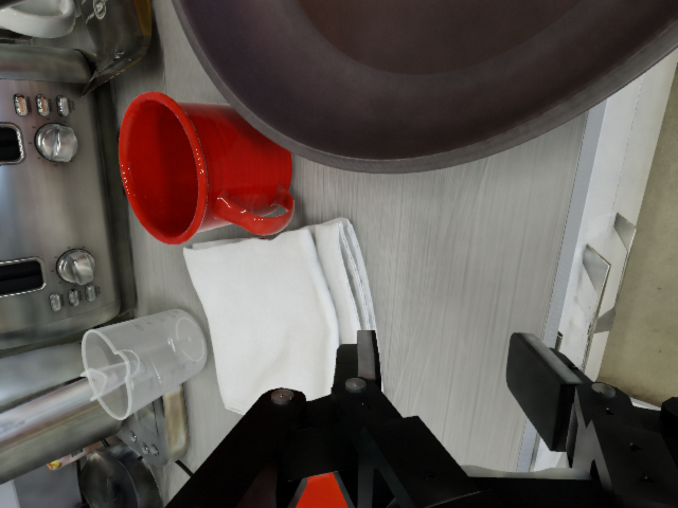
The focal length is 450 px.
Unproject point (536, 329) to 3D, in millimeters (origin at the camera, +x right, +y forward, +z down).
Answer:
(103, 236, 39)

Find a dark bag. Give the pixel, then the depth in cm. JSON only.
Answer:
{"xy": [111, 21], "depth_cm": 37.5}

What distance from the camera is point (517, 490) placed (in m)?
0.084

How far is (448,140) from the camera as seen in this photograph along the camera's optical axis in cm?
20.4

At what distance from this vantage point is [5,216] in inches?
15.32

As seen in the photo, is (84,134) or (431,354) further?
(84,134)

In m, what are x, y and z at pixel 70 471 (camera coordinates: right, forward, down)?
(-0.442, 0.746, 0.358)

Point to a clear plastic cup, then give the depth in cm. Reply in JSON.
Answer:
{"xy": [129, 381], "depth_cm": 36.7}

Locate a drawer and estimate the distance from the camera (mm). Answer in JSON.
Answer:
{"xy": [572, 324], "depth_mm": 526}

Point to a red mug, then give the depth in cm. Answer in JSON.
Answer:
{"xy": [181, 162], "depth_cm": 33.3}

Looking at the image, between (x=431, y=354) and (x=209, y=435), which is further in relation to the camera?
(x=209, y=435)

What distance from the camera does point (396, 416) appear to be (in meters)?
0.105

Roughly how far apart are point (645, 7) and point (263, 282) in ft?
0.860

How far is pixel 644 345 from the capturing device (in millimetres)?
1033

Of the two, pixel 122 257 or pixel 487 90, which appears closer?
pixel 487 90

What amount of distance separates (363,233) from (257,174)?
3.04 inches

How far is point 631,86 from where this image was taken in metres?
0.476

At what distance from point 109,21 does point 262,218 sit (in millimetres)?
250

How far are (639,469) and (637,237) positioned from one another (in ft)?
3.594

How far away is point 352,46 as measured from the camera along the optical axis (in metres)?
0.260

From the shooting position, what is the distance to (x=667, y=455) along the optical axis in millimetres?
85
